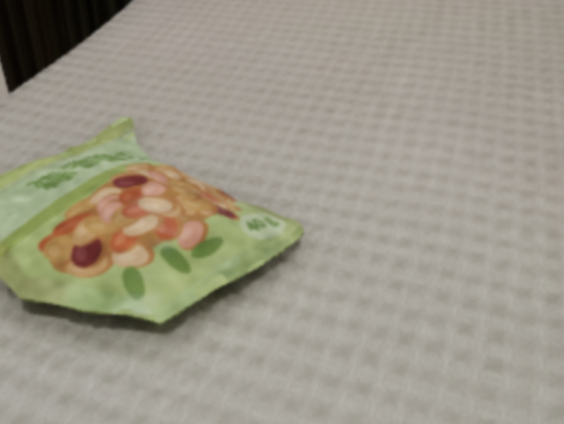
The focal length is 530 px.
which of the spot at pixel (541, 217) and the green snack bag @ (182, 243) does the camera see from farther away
The spot at pixel (541, 217) is further away.
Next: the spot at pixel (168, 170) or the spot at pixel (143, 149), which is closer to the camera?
The spot at pixel (168, 170) sits closer.
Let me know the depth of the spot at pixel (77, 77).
That's 29.8 cm.
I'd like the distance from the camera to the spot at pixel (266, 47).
33.7 cm, roughly.
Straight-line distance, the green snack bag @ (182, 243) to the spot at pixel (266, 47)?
About 19.7 cm.
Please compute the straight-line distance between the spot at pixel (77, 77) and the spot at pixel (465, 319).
My estimate is 23.6 cm.
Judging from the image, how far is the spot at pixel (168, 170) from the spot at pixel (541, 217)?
I get 13.8 cm.
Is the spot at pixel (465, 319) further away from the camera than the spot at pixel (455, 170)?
no
